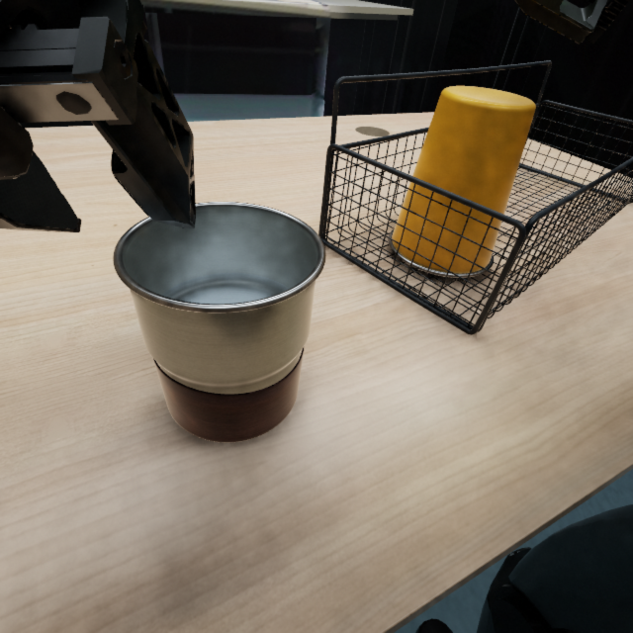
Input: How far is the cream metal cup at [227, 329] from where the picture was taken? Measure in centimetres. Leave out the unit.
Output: 13.4
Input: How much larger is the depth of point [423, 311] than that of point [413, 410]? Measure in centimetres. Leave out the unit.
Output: 6.6
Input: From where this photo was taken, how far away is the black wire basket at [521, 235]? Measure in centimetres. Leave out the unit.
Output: 20.9
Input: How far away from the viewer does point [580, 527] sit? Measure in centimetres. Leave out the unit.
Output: 28.5
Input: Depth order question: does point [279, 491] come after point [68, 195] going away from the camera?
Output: No
